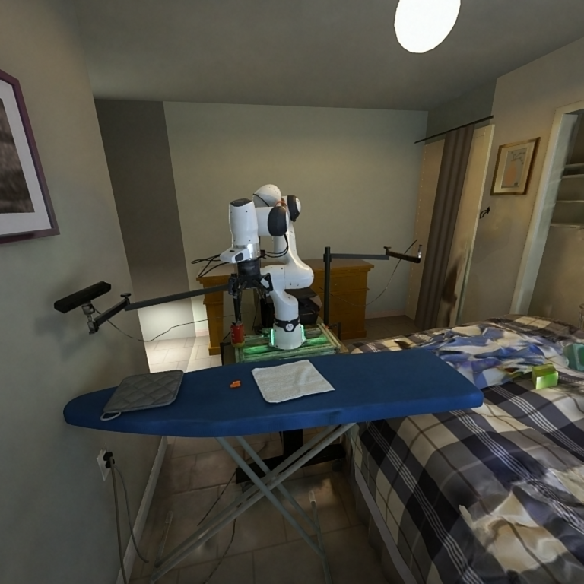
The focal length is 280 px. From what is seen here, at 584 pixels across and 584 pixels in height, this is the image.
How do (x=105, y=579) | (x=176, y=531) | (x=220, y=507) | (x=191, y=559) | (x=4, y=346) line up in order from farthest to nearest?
(x=220, y=507)
(x=176, y=531)
(x=191, y=559)
(x=105, y=579)
(x=4, y=346)

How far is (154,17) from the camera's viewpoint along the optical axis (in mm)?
1450

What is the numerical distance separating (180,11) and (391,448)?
224.8 centimetres

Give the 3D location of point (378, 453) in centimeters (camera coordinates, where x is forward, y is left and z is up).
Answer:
(111.2, -34.4, -64.4)

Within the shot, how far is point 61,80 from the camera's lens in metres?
1.021

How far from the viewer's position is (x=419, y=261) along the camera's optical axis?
1.245 meters

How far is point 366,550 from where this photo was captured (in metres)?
1.266

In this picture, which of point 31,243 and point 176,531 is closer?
point 31,243

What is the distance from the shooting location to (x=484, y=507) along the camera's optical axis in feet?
2.517

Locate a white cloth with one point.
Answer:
(277, 377)

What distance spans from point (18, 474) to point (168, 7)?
1983mm

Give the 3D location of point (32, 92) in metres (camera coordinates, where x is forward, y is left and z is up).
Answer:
(0.859, 0.800, 0.615)

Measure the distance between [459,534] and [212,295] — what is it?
2424mm

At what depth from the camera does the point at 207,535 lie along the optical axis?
112.9 centimetres

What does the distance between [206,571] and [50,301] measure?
128.5 cm

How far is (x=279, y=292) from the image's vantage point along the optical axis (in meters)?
1.238

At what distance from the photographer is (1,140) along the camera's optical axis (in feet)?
2.348

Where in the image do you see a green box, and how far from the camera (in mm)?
(545,379), 1118 mm

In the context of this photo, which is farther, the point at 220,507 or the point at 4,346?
the point at 220,507
